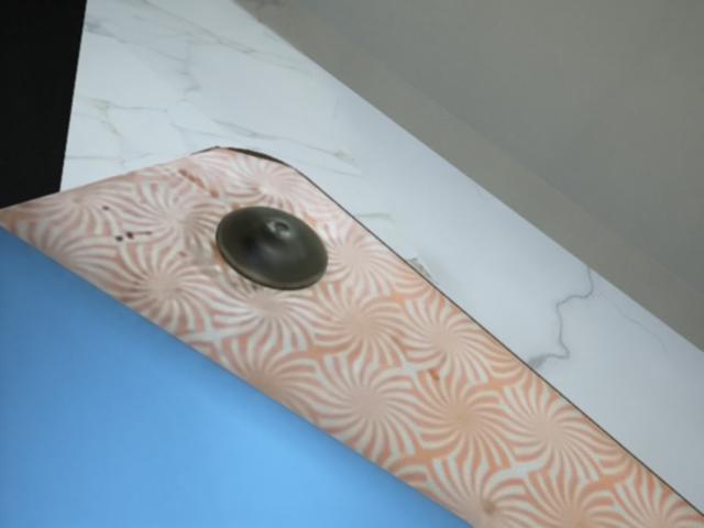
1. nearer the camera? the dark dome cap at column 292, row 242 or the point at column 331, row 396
point at column 331, row 396
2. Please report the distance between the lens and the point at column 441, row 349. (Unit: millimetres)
182
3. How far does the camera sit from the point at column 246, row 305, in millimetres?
167
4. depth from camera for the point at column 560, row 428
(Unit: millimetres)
177
